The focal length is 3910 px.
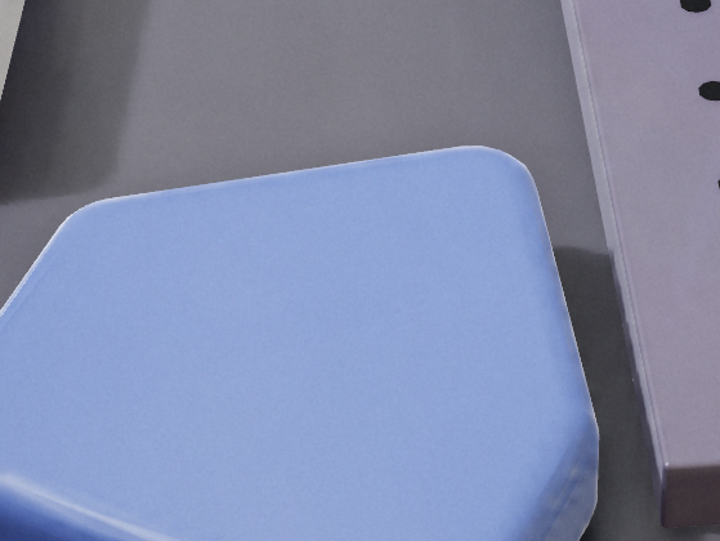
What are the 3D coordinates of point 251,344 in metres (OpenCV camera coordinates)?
(-0.016, 0.011, 0.578)

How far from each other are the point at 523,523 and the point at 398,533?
0.018 m

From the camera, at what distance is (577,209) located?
2.094 ft

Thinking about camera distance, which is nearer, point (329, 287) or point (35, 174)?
point (329, 287)

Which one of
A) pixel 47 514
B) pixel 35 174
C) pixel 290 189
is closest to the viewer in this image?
pixel 47 514

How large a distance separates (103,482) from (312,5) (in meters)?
0.151

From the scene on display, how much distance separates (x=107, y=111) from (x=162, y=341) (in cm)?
9.1

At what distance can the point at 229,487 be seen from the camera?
1.819ft

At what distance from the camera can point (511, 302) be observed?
585 mm

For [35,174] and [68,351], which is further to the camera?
[35,174]

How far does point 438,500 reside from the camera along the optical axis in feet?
1.810

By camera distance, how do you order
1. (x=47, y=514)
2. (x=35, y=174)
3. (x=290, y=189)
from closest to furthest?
(x=47, y=514)
(x=290, y=189)
(x=35, y=174)

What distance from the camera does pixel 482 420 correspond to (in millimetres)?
565

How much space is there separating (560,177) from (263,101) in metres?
0.054

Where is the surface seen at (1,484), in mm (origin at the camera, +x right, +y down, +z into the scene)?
(-51, 30, 557)

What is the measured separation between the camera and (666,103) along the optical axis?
63.9cm

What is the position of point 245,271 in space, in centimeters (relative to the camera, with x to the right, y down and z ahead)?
(-1.7, 0.0, 59.2)

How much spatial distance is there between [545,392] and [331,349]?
0.033m

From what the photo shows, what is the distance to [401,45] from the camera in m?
0.674

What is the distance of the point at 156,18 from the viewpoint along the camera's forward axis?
0.681 meters

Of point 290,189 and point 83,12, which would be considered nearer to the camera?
point 290,189

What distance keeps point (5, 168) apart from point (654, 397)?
0.127 meters

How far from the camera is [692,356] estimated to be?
23.22 inches
